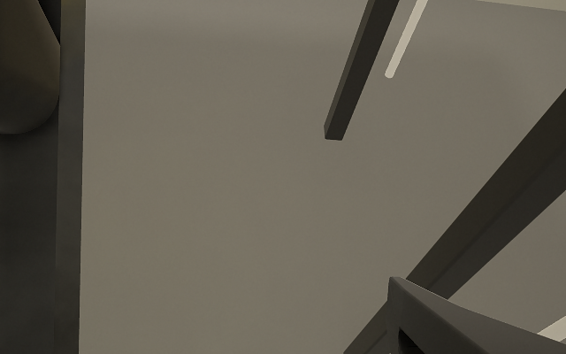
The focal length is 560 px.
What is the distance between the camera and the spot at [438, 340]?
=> 102mm
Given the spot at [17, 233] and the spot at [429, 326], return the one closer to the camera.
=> the spot at [17, 233]
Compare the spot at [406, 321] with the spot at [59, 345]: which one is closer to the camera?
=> the spot at [59, 345]
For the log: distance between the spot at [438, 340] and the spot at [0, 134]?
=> 93mm
